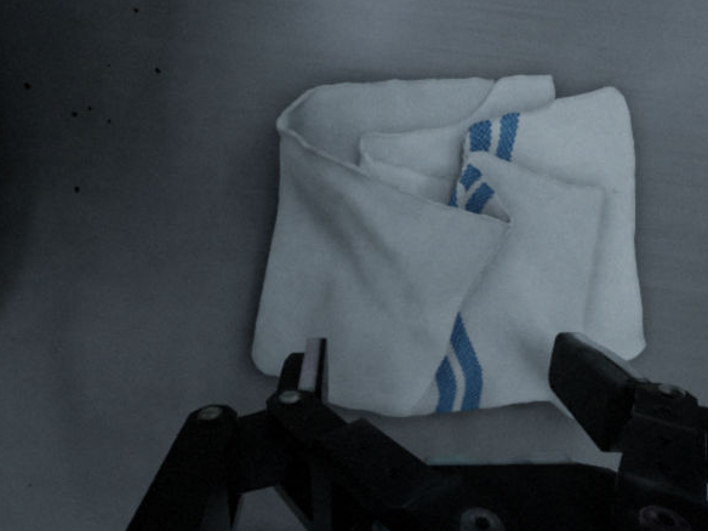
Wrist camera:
straight-line distance point 531,369 to the white towel at 470,213 (centimetres) = 10
depth of the white towel at 470,213 (centimetres) = 19
Distance (point 447,415, point 672,452) (centimetres) = 19
